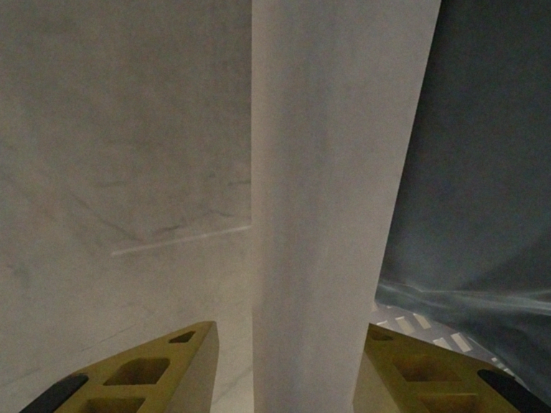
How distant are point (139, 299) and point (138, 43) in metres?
0.113

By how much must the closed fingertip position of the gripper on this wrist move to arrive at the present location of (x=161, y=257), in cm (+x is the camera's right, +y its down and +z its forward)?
(-5.6, -1.6, 4.6)

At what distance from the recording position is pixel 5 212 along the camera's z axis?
10.8cm

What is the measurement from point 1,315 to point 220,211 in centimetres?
10.3

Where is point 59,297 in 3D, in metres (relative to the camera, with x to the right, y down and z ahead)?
(-0.097, 0.041, 0.128)

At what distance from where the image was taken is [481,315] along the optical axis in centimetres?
10.5

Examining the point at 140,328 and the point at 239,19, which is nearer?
the point at 239,19

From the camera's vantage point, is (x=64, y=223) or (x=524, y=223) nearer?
(x=524, y=223)

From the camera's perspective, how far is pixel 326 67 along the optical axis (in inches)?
0.74

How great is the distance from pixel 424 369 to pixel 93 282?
0.134 metres

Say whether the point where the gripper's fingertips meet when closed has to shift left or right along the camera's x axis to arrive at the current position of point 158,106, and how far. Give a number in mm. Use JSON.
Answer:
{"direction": "left", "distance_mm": 46}

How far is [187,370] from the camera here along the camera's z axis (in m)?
0.063

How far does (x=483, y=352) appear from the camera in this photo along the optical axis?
0.133 m

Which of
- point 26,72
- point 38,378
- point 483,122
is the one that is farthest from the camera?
point 38,378

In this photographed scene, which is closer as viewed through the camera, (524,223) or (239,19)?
(524,223)

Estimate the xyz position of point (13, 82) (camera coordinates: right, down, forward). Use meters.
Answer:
(-0.086, -0.041, 0.094)

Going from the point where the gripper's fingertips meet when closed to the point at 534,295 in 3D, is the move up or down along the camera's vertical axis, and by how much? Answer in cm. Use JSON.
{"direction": "up", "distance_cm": 2.4}

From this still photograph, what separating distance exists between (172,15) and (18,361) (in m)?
0.167

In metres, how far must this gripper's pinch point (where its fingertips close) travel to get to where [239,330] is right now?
0.091

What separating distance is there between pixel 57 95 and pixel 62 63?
0.011 metres

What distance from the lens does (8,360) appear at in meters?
0.132

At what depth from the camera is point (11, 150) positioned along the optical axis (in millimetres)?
101

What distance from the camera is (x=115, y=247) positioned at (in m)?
0.127

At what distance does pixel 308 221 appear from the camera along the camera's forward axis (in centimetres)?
2.3

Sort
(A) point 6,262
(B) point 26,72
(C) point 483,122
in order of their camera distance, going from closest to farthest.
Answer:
(C) point 483,122 → (B) point 26,72 → (A) point 6,262

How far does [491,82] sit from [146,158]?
11.7 centimetres

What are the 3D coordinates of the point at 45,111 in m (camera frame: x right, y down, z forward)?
(-0.081, -0.033, 0.100)
